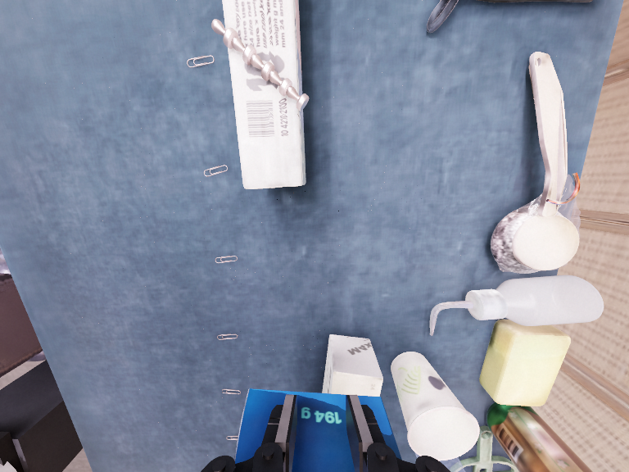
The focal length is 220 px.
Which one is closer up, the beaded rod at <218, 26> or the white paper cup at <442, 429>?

Pretty sure it's the beaded rod.

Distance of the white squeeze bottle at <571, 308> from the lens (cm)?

Close to 22.6 cm.

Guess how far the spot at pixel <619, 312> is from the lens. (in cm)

It's roughly 65.2 cm from the lens.

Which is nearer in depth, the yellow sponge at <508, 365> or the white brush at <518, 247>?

The white brush.

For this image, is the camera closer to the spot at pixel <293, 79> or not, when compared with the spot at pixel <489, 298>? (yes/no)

yes

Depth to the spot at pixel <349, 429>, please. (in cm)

The depth is 12.3 cm.

